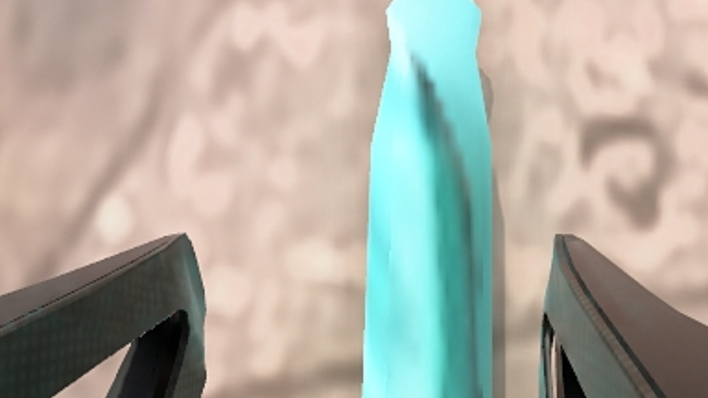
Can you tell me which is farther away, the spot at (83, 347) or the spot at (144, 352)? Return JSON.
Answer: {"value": "spot at (144, 352)"}
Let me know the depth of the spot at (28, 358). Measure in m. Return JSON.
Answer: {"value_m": 0.074}
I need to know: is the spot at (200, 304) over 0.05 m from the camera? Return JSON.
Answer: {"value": true}
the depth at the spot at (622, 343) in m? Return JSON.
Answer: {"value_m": 0.061}
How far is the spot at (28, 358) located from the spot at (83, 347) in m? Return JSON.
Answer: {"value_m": 0.009}
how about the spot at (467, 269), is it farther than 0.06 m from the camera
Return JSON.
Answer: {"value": true}
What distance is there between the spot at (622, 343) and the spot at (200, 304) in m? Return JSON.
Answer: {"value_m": 0.072}
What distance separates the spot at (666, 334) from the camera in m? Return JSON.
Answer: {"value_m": 0.061}
